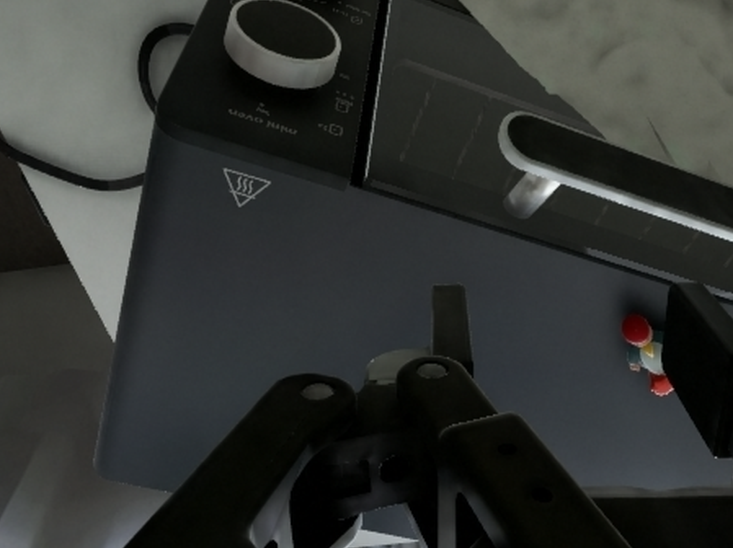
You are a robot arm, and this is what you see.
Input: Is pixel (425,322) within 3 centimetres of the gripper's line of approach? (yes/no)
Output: No.
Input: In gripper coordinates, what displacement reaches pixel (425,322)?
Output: Left: 3.0 centimetres / down: 5.9 centimetres / forward: 12.6 centimetres.
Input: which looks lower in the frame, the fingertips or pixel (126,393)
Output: Pixel (126,393).
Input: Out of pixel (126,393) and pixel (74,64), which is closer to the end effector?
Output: pixel (126,393)
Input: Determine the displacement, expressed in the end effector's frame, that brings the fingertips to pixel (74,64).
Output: Left: 23.4 centimetres / up: 2.3 centimetres / forward: 31.6 centimetres.
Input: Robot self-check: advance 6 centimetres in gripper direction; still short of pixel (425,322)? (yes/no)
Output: Yes.
